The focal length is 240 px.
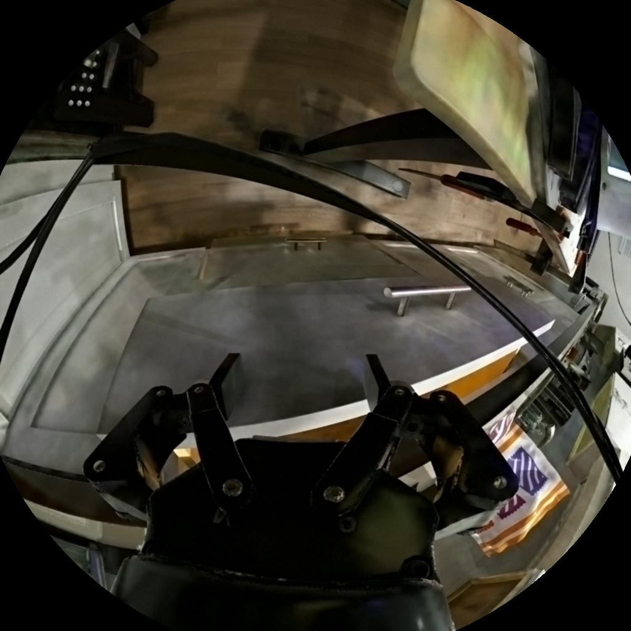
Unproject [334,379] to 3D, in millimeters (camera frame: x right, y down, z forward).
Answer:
(13, 42, 153)

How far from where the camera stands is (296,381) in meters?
0.15

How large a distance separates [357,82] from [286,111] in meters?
0.34

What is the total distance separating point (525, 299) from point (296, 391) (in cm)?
45.1

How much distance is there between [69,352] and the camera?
10.16 inches

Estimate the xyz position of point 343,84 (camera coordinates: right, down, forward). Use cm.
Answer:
(11.2, -92.2, 62.7)

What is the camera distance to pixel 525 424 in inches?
28.60

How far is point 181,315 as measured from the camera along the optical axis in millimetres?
196

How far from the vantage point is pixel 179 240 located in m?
0.79

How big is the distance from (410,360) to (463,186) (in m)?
0.19

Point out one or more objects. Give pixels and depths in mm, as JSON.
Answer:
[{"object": "black boxy furniture", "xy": [142, 115], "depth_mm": 416}]

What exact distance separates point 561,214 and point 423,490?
0.87 meters

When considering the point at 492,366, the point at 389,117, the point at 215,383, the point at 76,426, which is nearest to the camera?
the point at 215,383

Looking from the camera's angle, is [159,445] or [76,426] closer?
[159,445]

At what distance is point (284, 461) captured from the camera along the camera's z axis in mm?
64

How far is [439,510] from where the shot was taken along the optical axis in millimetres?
45

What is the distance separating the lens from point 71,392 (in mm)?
201

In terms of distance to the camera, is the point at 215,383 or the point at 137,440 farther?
the point at 215,383
